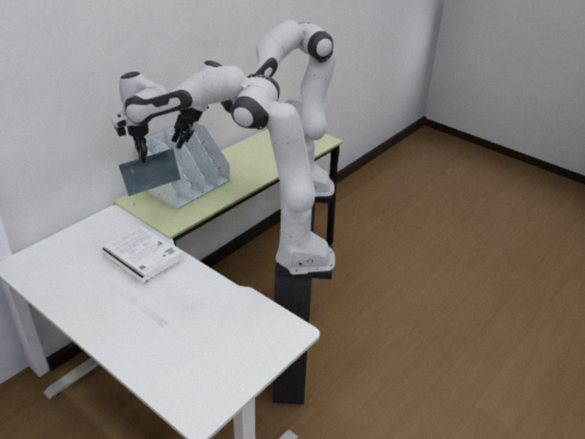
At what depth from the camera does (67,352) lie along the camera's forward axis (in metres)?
2.769

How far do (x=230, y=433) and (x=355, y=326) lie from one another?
2.856 feet

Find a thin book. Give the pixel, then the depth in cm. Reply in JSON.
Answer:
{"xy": [144, 177], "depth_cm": 224.4}

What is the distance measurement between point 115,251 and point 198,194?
1.756 ft

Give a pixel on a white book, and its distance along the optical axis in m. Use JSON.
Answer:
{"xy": [146, 255], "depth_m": 2.259}

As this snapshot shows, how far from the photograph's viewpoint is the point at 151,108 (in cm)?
190.3

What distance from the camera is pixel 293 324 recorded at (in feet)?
6.764

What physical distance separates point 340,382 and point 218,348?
0.965 meters

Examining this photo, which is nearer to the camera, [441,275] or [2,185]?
[2,185]

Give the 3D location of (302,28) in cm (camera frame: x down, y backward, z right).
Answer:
(-72.4, -222.4, 4.0)

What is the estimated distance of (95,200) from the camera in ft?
8.379

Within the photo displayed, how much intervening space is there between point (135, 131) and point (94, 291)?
0.612 meters

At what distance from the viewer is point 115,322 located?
2.045 meters

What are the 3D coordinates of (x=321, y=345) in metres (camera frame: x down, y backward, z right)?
(0.628, -2.915, 0.146)

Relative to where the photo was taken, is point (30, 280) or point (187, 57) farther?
point (187, 57)

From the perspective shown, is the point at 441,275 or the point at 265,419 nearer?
the point at 265,419

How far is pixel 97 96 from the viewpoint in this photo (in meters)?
2.348

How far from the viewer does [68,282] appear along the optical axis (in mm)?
2203

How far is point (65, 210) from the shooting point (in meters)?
2.456
